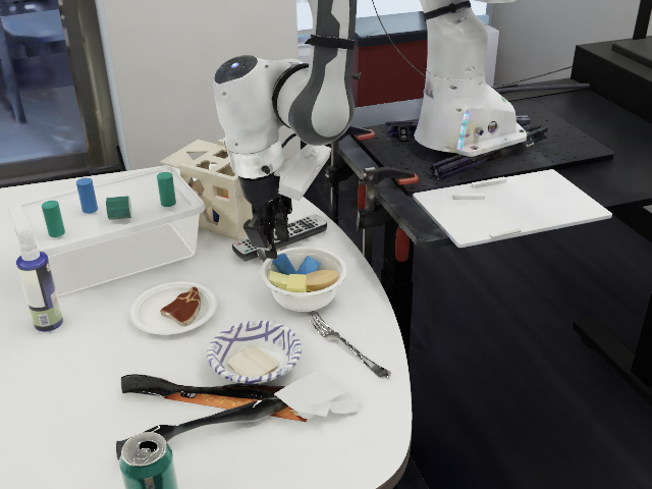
Is it the case that the white rectangular slab @ <496, 214> lies farther from the camera than the white napkin @ <316, 400>? Reply YES or NO. YES.
which one is more distant the spot at <262, 30> or the spot at <278, 476> The spot at <262, 30>.
So how far away from us is the brown toy food @ <183, 315> in this picture in metres? About 1.32 m.
What distance is the white translucent plastic bin @ <76, 277> from the camera at in metres? About 1.39 m.
If I'm looking through this camera, how far away is the blue spray bottle @ <38, 278> in metres? About 1.25 m.
Is distance camera to the spot at <559, 93> smaller than 5 m? Reply YES or NO. YES.
how far the brown toy food @ <183, 315> from the white napkin @ <316, 400>
Answer in metres. About 0.33 m.
Guess how far the spot at <371, 278> is from the lens. Answer in metres. About 1.44 m.
